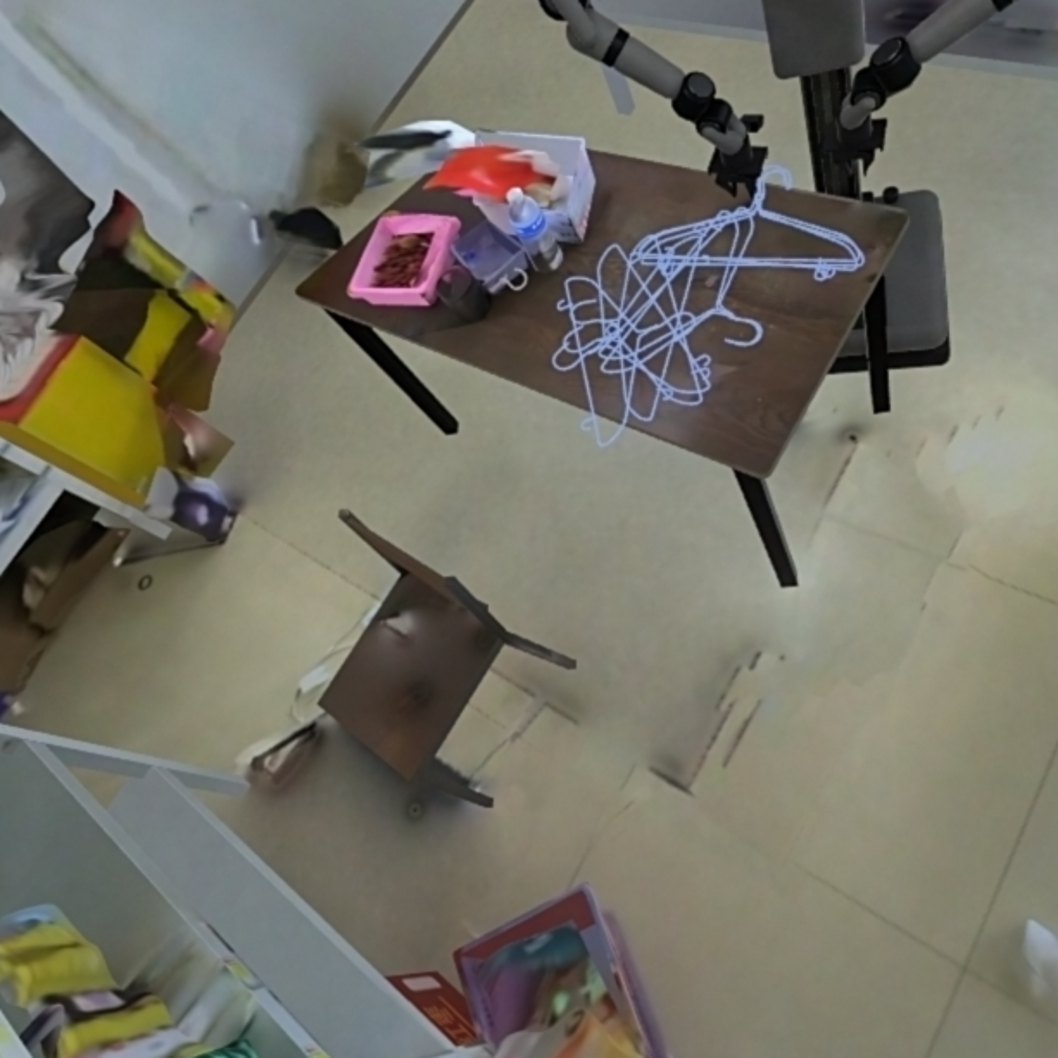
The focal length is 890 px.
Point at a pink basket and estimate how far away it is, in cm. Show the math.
Pixel: (404, 252)
Edge pixels: (387, 303), (429, 214)
Size in pixels = sqrt((429 - 387)^2 + (303 - 214)^2) = 98 px
True size: about 22.9 cm
Distance from the camera = focal length * true size / size in pixels = 890 * 22.9 / 98 = 208.0 cm
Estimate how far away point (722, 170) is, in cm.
168.3
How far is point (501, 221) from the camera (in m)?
2.005
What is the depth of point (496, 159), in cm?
197.1
